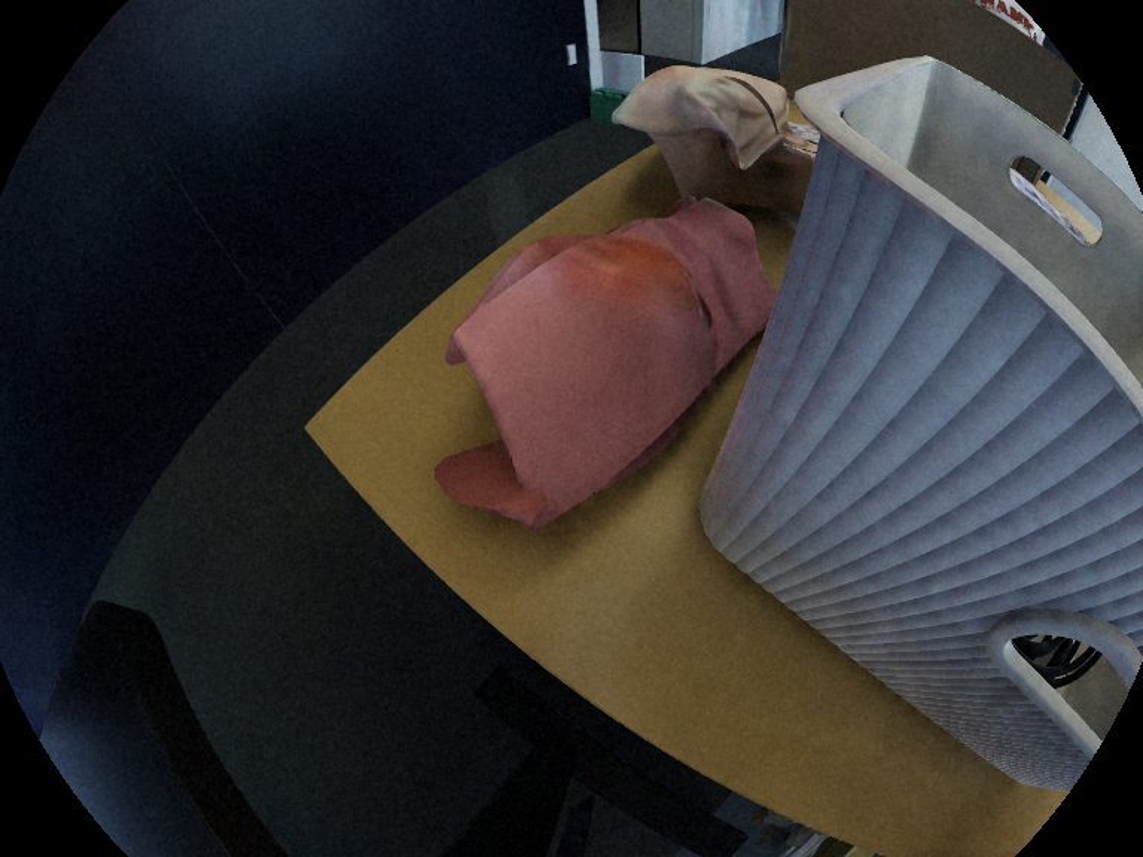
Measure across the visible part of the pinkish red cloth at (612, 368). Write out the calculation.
Actual span ≈ 9.5 cm
Endpoints: (497, 274), (683, 426)
Span in pixels = sqrt((683 - 497)^2 + (426 - 274)^2) = 240 px
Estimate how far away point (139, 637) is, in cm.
7.3
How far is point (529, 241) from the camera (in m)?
0.28
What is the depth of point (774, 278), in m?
0.24
